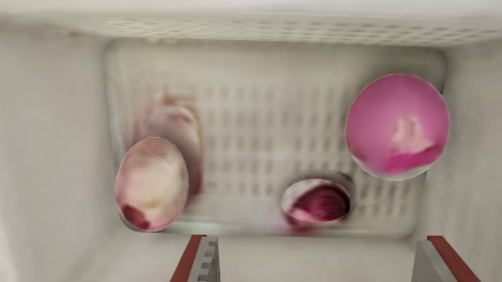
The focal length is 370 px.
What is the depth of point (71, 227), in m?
0.17
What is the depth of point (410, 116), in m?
0.15
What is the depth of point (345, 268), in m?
0.20
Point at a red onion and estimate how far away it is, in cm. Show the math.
Location: (382, 135)
Edge pixels: (359, 165), (436, 89)
Size in the image = √((436 - 359)² + (165 - 89)²) = 108 px
Real size ≈ 4.8 cm
Depth = focal length · real size / size in the image = 370 · 4.8 / 108 = 16.4 cm
